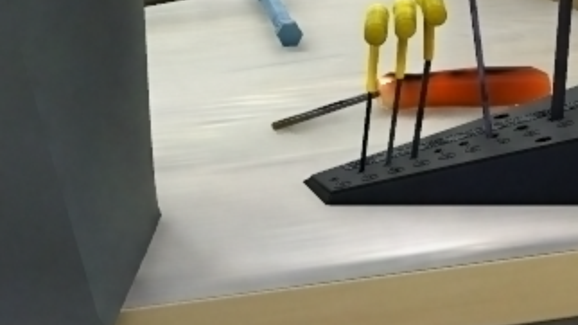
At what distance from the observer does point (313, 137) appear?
73.36 inches

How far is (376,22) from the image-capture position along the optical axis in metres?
1.67

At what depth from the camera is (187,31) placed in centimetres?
218.3

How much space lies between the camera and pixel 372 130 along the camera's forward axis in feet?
6.17

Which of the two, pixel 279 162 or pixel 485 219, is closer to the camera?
pixel 485 219

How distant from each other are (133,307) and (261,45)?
2.130 ft

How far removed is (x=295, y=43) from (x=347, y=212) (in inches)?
17.74

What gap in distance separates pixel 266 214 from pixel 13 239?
254 mm

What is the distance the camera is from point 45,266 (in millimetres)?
1465

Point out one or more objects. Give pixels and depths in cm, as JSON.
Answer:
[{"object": "hex key stand", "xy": [474, 164], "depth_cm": 170.1}]

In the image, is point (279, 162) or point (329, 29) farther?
point (329, 29)

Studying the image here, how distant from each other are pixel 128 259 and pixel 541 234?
0.25m

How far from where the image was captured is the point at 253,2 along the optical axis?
229.0 cm

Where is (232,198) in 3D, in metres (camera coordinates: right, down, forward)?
(-0.034, 0.022, 1.718)

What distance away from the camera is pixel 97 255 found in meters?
1.50

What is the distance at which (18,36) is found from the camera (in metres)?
1.46

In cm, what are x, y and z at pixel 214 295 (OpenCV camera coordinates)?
(-4.0, 7.1, 152.9)
